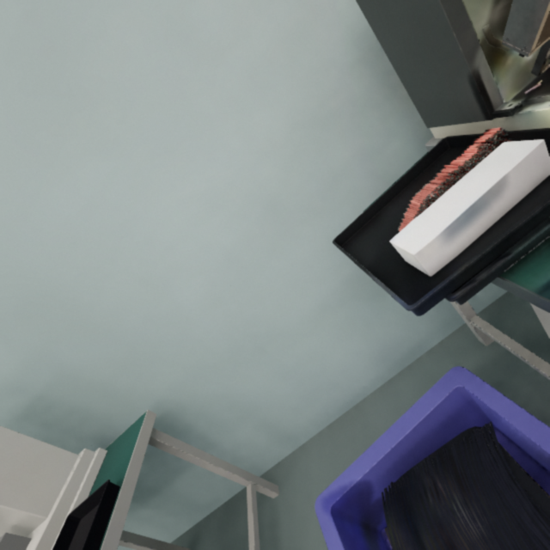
depth reading for the spot at pixel (381, 466) ... 79.4 centimetres
depth reading for the long white block at (509, 177) ... 38.4 centimetres
depth reading for the spot at pixel (473, 351) ... 104.9 centimetres
